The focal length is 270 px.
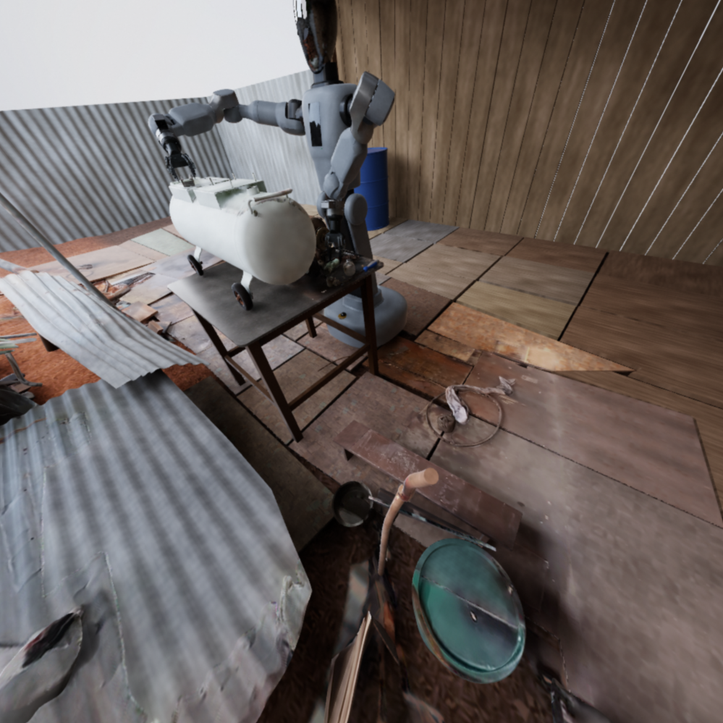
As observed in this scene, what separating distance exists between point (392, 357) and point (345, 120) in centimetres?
126.4

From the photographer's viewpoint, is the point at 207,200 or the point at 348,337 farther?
the point at 348,337

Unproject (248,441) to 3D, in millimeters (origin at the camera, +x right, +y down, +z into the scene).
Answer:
(-621, 446, 1478)

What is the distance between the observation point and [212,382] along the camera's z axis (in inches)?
72.83

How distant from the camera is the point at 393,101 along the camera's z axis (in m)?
0.797

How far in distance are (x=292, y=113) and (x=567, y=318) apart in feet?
7.171

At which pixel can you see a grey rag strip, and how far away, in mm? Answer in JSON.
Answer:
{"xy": [461, 411], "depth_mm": 1469}

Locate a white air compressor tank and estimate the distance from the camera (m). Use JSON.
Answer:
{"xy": [267, 237], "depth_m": 0.847}

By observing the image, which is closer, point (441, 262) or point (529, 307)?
point (529, 307)

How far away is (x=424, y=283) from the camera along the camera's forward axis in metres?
2.578

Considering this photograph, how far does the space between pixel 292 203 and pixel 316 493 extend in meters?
1.189

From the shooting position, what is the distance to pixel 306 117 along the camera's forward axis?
1.188 meters

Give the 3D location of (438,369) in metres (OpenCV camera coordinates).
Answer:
(0.504, 0.055, 1.735)

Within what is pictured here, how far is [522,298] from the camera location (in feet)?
7.325

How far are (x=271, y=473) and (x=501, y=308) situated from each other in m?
2.047

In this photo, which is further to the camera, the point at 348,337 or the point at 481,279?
the point at 481,279

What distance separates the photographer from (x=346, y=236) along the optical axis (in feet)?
4.872

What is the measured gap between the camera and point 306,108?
1166mm

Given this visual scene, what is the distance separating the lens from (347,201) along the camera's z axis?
1339 millimetres
